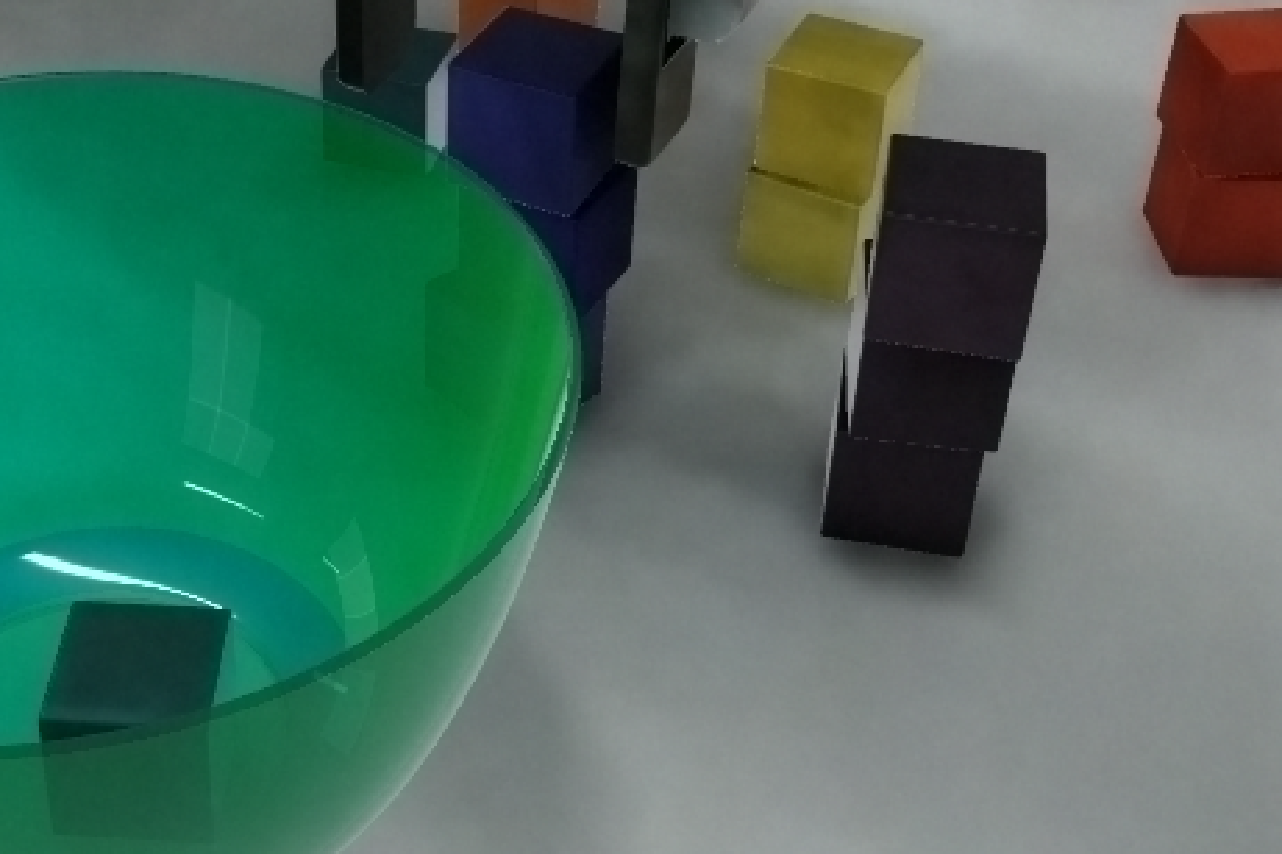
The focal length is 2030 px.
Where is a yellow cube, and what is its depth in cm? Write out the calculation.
Location: (863, 76)
Edge pixels: (817, 183), (856, 22)
Apparent span = √((856 - 817)² + (183 - 22)²) = 166 px
Real span ≈ 3.5 cm
Depth = focal length · real span / apparent span = 2030 · 3.5 / 166 = 42.8 cm
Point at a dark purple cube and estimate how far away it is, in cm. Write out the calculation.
Location: (944, 204)
Edge pixels: (943, 350), (974, 145)
Apparent span = √((974 - 943)² + (350 - 145)²) = 207 px
Real span ≈ 3.4 cm
Depth = focal length · real span / apparent span = 2030 · 3.4 / 207 = 33.3 cm
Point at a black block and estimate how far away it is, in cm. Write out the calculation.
Location: (902, 513)
Edge pixels: (829, 442), (981, 465)
Apparent span = √((981 - 829)² + (465 - 442)²) = 154 px
Real span ≈ 2.6 cm
Depth = focal length · real span / apparent span = 2030 · 2.6 / 154 = 34.3 cm
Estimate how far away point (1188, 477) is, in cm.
38.4
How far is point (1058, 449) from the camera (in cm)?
39.1
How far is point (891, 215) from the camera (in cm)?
32.0
